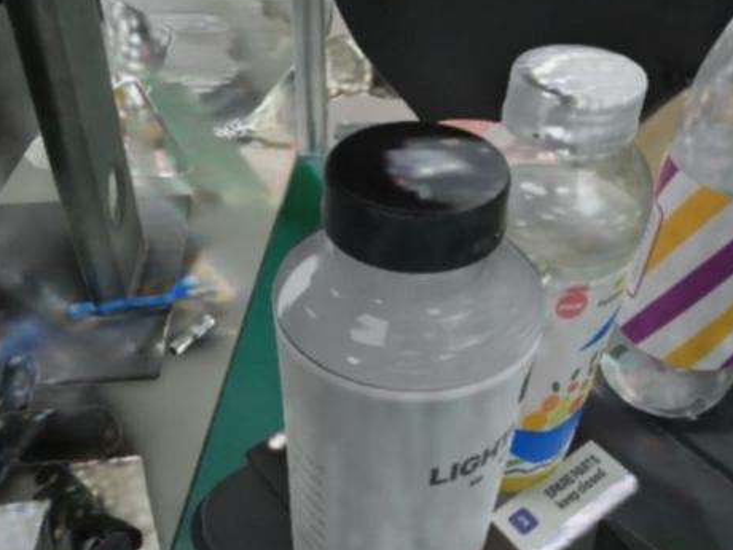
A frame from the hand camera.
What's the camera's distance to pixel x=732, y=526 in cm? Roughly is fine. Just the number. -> 29
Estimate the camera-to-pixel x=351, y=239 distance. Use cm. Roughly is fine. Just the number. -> 15
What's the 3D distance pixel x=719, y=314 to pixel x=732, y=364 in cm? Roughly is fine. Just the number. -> 4
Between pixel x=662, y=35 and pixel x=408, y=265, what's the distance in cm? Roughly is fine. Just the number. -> 78
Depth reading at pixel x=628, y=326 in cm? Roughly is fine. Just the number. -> 32
